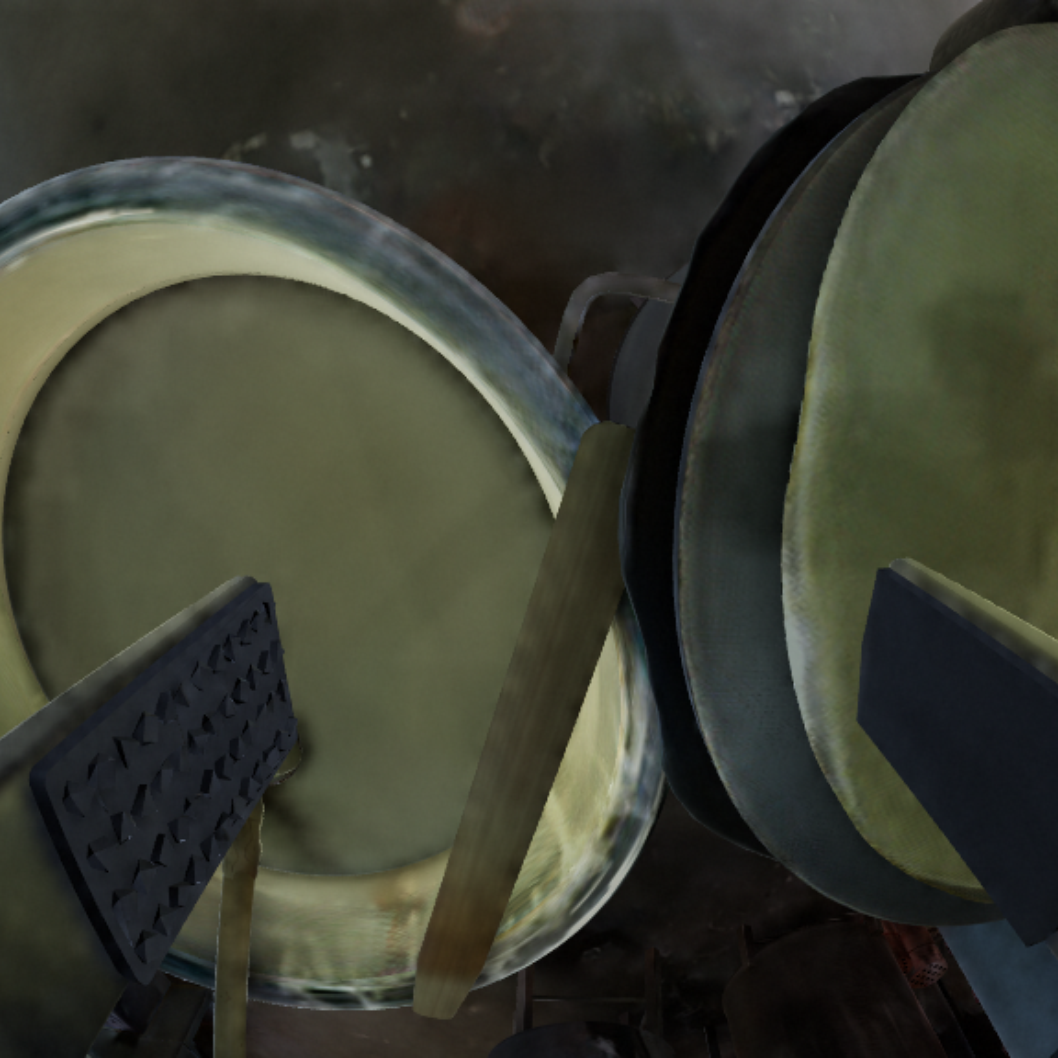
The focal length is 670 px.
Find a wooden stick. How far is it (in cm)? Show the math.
Location: (509, 766)
Edge pixels: (494, 711), (570, 735)
Size in pixels = √((570 − 494)² + (735 − 711)²) = 80 px
True size ≈ 4.0 cm
Distance = focal length × true size / size in pixels = 670 × 4.0 / 80 = 33.5 cm
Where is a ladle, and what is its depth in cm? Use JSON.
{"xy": [236, 867], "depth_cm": 41.8}
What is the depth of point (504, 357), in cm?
26.7
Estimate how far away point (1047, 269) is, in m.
0.174
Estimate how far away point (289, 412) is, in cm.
39.4
